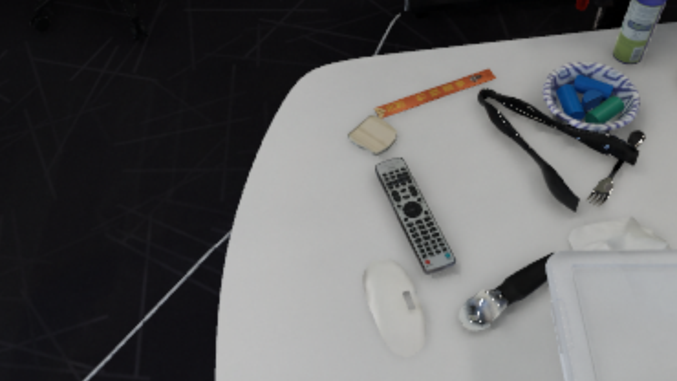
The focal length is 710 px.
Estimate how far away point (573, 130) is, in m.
1.140
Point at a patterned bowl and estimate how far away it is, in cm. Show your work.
Pixel: (549, 90)
Opposite edges: (543, 97), (640, 97)
Apparent span = 640 − 543 = 97 px
Physical span ≈ 15.2 cm
Depth = focal length × physical span ÷ apparent span = 710 × 15.2 ÷ 97 = 111.3 cm
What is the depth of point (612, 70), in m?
1.192
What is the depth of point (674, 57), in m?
1.244
